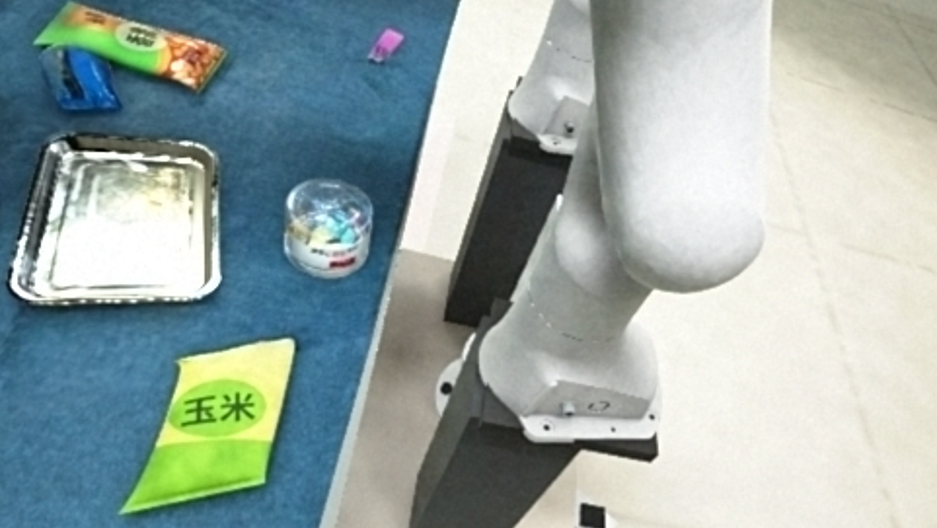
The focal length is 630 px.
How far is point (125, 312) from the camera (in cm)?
65.7
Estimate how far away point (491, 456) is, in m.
0.77
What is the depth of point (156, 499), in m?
0.55
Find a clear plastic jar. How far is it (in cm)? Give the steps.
Location: (341, 217)
Edge pixels: (328, 179), (328, 270)
Span in pixels = 270 − 179 = 91 px
Actual span ≈ 11.0 cm
Distance = focal length × actual span ÷ span in pixels = 630 × 11.0 ÷ 91 = 76.2 cm
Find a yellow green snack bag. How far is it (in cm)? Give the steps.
Location: (217, 404)
Edge pixels: (167, 411), (270, 449)
Span in pixels = √((270 − 167)² + (449 − 411)²) = 110 px
Actual span ≈ 10.0 cm
Distance = focal length × actual span ÷ span in pixels = 630 × 10.0 ÷ 110 = 57.3 cm
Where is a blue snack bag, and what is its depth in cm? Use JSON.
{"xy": [90, 78], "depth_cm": 80.9}
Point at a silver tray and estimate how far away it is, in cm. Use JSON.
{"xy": [96, 211], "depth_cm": 72.1}
